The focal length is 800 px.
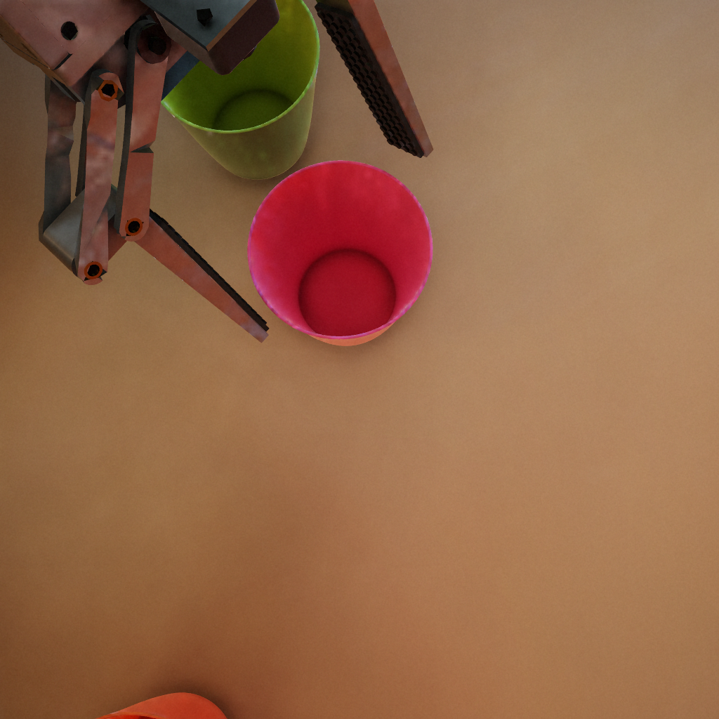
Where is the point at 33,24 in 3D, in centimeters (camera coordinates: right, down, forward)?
(-8.1, -8.3, 19.8)

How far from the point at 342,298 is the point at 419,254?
0.238 feet

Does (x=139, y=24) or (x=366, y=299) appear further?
(x=366, y=299)

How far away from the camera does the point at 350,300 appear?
1.356ft

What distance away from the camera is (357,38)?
0.281 m

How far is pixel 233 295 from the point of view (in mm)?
298

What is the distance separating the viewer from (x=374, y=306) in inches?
16.24

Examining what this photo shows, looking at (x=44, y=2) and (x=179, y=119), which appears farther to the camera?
(x=179, y=119)

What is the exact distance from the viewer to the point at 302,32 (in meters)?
0.367

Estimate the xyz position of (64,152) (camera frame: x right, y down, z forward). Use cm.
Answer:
(-9.4, -6.6, 25.5)

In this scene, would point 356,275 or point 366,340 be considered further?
point 356,275

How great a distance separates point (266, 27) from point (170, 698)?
0.922 ft

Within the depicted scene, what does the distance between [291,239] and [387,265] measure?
0.057m

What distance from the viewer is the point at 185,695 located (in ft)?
1.209

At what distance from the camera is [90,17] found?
206 millimetres

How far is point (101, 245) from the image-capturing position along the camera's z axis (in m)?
0.246

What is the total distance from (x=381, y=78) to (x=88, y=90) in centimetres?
11.4
